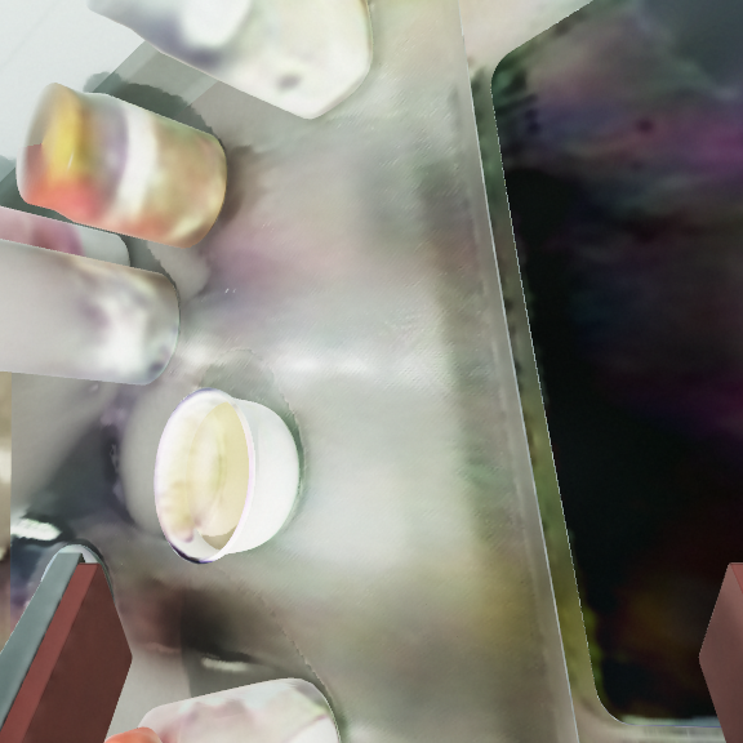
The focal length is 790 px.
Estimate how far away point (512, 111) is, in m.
0.434
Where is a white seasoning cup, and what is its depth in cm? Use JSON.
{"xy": [254, 477], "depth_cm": 48.6}
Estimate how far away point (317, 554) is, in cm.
52.1
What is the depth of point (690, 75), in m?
0.367
